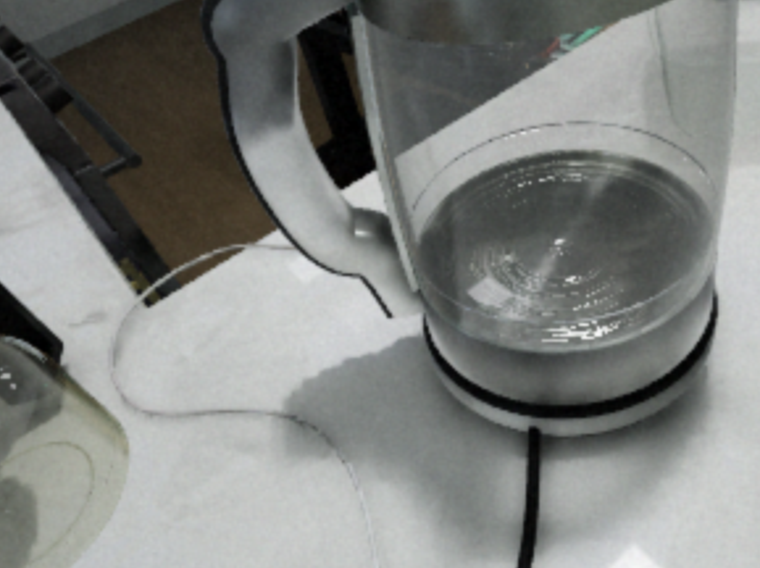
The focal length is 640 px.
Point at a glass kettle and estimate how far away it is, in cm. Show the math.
Location: (522, 272)
Edges: (244, 178), (727, 178)
Span in pixels = 727 - 244 = 483 px
Actual span ≈ 19.1 cm
Depth = focal length · actual span / span in pixels = 640 · 19.1 / 483 = 25.3 cm
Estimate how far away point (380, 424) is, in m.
0.342
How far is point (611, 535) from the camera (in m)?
0.281
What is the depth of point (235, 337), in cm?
40.5
